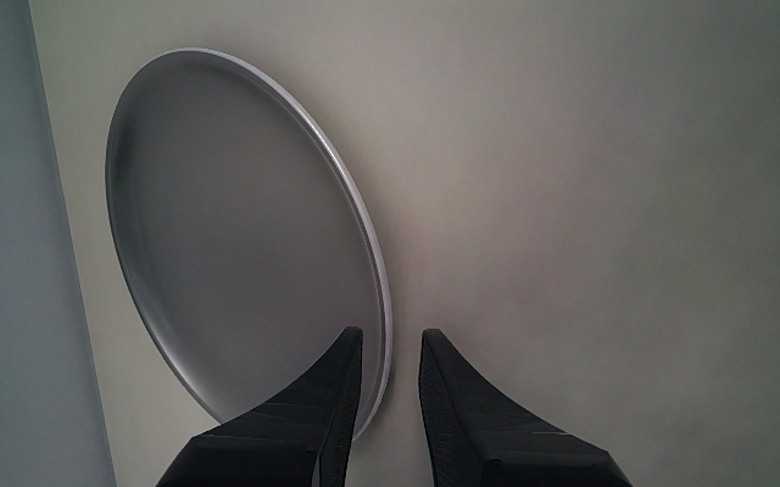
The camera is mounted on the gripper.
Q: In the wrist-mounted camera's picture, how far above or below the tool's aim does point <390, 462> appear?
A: 7.2 centimeters down
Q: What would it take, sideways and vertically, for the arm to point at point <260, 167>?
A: 5.8 centimeters left, 6.1 centimeters up
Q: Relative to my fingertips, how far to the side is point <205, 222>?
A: 10.1 centimeters left
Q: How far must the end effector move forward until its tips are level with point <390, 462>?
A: approx. 1.8 centimeters
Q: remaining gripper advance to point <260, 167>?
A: approx. 4.7 centimeters
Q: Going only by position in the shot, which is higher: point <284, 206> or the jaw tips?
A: point <284, 206>
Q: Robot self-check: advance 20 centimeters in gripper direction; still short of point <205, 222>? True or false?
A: false
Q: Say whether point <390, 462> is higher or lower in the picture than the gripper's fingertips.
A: lower
